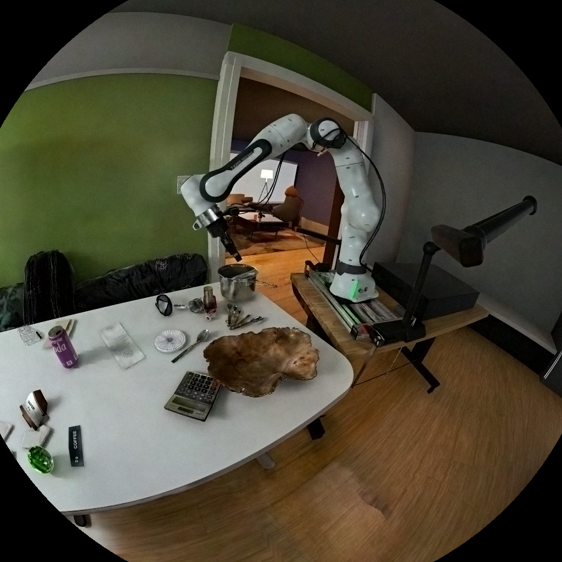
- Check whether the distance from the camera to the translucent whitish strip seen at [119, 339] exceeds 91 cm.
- no
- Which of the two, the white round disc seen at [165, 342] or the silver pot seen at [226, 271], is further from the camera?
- the silver pot
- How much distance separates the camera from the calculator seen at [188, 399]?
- around 42.8 cm
